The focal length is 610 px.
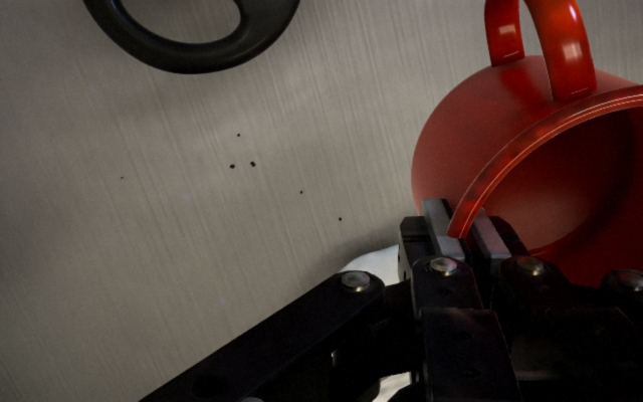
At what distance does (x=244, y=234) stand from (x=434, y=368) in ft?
0.953

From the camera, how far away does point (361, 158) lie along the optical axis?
1.168ft

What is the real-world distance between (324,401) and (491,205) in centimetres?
13.4

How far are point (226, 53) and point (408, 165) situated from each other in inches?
6.54

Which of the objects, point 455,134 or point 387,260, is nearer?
point 455,134

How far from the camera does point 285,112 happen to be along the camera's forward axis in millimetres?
344

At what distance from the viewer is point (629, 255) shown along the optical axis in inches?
8.07

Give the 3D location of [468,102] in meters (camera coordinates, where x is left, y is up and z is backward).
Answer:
(-0.044, 0.030, -0.184)

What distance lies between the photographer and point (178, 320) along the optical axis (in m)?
0.392

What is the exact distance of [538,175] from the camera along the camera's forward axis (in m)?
0.220

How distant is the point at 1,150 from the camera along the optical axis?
345 millimetres

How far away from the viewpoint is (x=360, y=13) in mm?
325

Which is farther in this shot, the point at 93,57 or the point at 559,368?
the point at 93,57

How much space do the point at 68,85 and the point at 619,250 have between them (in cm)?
28.2

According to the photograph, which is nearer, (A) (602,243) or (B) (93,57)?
(A) (602,243)

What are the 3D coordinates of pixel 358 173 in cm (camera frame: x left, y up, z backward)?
(-2.2, 1.6, -35.9)

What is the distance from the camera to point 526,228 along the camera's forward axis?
8.97 inches
